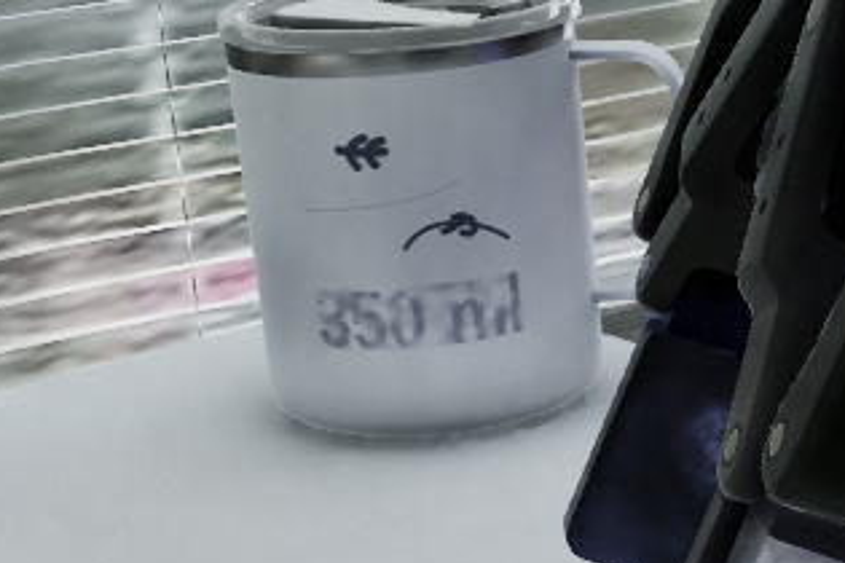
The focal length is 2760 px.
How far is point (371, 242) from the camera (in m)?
0.684
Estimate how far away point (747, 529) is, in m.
0.337
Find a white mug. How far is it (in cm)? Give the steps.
Position in the image: (481, 213)
Edge pixels: (452, 45), (476, 431)
Apparent span = √((476 − 452)² + (431 − 45)²) = 387 px
True span ≈ 9.8 cm
Depth = focal length × true span ÷ apparent span = 2760 × 9.8 ÷ 387 = 69.9 cm
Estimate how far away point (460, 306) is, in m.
0.691
